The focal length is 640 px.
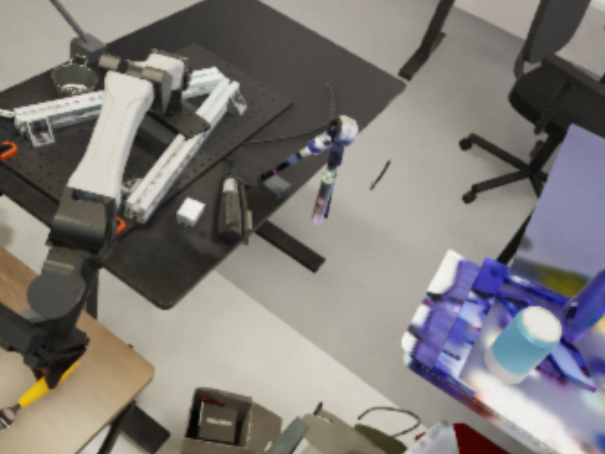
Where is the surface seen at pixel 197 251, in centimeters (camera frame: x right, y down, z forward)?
(-19.1, 4.4, 115.3)

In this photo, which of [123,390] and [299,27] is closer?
[123,390]

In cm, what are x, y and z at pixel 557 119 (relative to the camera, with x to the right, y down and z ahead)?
(92.4, -39.0, 230.5)

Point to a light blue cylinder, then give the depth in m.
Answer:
(505, 357), 1.051 m

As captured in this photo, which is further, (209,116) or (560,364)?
(209,116)

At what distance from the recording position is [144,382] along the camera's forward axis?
993 mm

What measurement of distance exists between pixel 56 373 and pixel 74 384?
6.4 cm

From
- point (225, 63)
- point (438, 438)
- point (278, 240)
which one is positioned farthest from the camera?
point (278, 240)

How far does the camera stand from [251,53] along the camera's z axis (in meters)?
1.638

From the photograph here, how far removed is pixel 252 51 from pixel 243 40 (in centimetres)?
5.0

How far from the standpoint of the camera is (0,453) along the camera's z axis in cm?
87.1

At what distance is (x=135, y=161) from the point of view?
124.9 centimetres

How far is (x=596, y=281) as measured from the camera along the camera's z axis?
42.85 inches

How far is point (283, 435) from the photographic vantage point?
4.175ft

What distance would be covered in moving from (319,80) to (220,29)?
0.303 meters

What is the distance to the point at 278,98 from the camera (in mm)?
1513

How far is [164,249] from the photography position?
113.7 centimetres

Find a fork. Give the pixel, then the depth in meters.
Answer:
(4, 418), 0.880 meters

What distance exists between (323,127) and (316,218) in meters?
0.502
